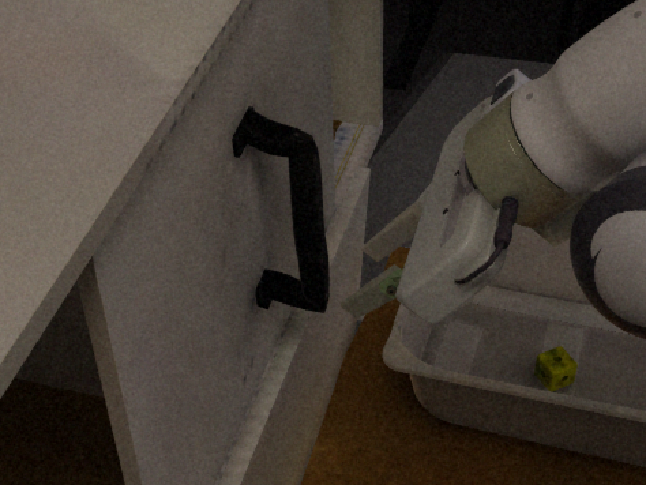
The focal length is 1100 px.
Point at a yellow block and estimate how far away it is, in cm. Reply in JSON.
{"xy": [563, 369], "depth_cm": 127.1}
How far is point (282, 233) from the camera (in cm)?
102.2
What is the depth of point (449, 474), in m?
1.226
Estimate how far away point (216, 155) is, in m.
0.814
